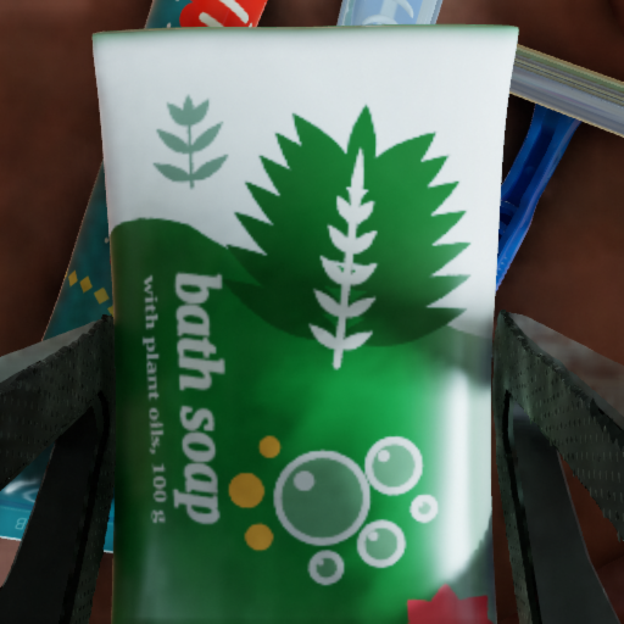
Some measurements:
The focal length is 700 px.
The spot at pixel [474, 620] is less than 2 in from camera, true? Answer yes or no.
No
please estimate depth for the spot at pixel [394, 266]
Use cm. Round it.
Estimated at 9 cm.
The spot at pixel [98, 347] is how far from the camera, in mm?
91 mm, roughly.
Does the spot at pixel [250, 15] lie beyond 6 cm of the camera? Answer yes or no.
Yes
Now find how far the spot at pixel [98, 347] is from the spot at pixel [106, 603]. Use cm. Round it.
approx 10 cm
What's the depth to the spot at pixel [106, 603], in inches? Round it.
Close to 6 in.
